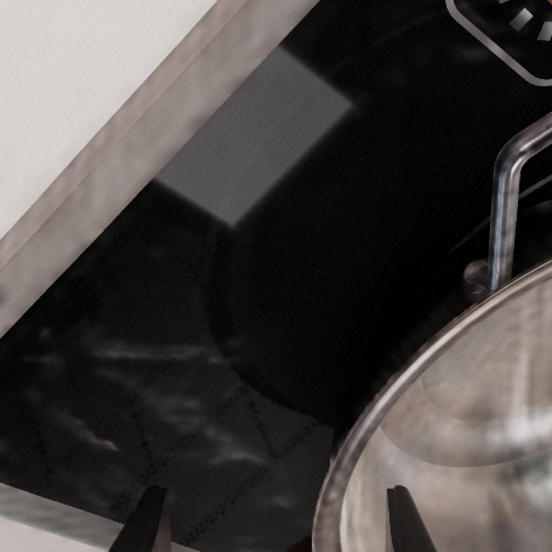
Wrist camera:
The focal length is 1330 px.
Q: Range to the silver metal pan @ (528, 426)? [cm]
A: roughly 24.2 cm
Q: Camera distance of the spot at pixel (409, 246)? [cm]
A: roughly 20.3 cm
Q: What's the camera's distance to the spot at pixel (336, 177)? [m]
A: roughly 0.189 m
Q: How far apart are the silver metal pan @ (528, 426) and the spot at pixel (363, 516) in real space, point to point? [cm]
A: roughly 3.9 cm
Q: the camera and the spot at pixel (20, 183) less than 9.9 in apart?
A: yes
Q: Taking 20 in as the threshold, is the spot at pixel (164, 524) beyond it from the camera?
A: no
